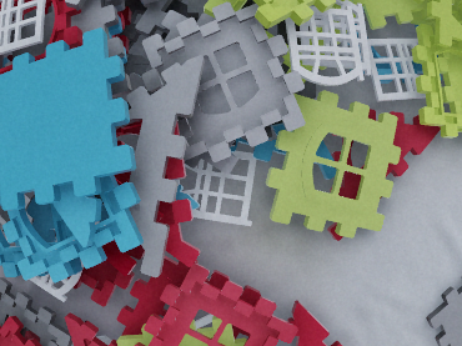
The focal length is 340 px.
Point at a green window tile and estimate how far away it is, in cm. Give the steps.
Pixel: (296, 196)
Edge pixels: (317, 231), (347, 111)
Size in the image = √((347 - 317)² + (231 - 111)²) = 124 px
Physical size ≈ 4.8 cm
Distance from the camera = focal length · physical size / size in the image = 340 · 4.8 / 124 = 13.2 cm
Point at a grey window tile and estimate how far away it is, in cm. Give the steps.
Pixel: (231, 31)
Edge pixels: (199, 28), (251, 146)
Size in the image = √((251 - 199)² + (146 - 28)²) = 129 px
Physical size ≈ 4.7 cm
Distance from the camera = focal length · physical size / size in the image = 340 · 4.7 / 129 = 12.4 cm
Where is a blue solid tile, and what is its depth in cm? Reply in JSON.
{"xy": [56, 118], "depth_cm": 9.6}
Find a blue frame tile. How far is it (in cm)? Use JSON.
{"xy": [59, 262], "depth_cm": 10.0}
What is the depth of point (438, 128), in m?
0.133
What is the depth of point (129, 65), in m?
0.138
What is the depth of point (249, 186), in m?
0.135
